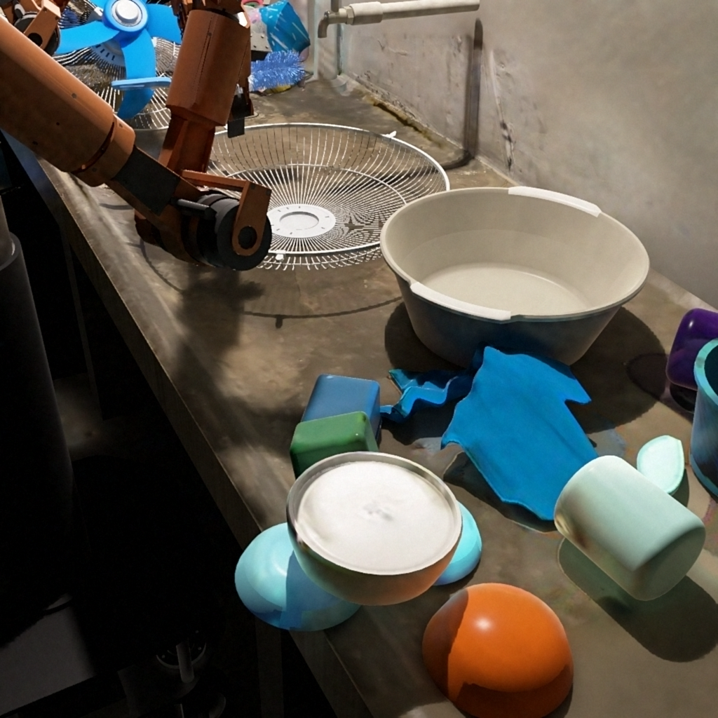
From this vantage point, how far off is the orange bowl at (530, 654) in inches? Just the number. 25
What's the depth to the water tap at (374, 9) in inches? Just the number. 50
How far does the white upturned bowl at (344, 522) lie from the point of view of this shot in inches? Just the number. 27
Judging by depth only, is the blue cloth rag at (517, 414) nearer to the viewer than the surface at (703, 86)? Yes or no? yes
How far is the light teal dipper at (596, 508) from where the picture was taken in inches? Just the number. 29
